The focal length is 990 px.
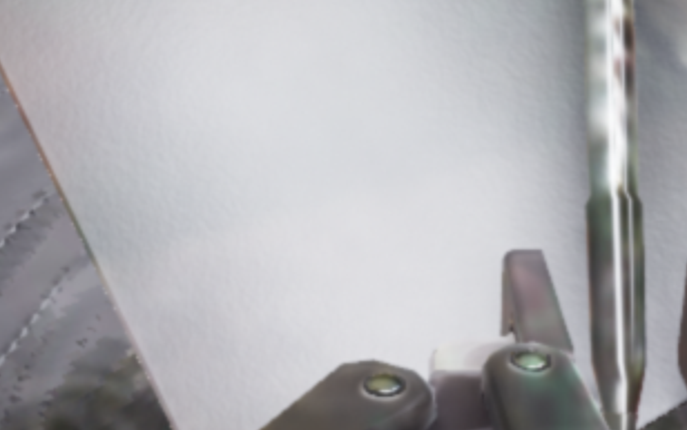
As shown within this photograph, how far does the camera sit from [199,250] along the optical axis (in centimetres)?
20.3

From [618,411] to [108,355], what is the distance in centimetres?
96.4

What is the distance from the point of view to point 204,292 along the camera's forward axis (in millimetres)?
201

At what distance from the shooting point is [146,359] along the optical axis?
0.199 metres

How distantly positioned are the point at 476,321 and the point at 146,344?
0.066 meters

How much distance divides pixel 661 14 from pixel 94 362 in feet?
3.170

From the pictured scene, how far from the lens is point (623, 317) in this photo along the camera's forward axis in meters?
0.180

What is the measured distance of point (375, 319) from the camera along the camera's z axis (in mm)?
197

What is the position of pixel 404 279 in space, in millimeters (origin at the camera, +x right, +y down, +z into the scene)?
(12, 13, 198)

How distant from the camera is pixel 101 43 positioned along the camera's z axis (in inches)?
8.51

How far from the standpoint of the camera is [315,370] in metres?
0.196

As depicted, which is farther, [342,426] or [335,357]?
[335,357]

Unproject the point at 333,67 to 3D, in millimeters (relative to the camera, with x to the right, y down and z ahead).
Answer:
(-2, -31, 209)

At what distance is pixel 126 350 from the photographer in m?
1.085

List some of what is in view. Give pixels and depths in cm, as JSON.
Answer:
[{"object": "pen", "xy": [605, 239], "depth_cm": 18.4}]

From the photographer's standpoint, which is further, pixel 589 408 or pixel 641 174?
pixel 641 174
